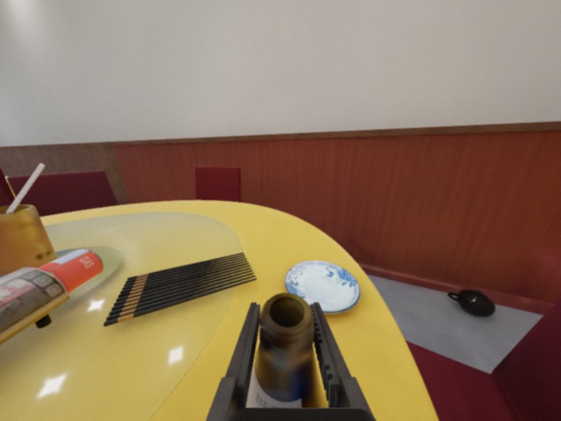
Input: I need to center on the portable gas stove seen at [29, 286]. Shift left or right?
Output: left
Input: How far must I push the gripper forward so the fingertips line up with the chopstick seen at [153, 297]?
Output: 0.215m
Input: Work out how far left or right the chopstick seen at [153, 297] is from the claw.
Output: left: 0.254m
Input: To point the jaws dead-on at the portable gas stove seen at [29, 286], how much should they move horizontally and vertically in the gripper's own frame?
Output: left: 0.389m and down: 0.056m
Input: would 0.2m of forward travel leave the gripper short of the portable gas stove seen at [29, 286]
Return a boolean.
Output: false
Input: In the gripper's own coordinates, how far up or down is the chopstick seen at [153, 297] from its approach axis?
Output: down: 0.116m
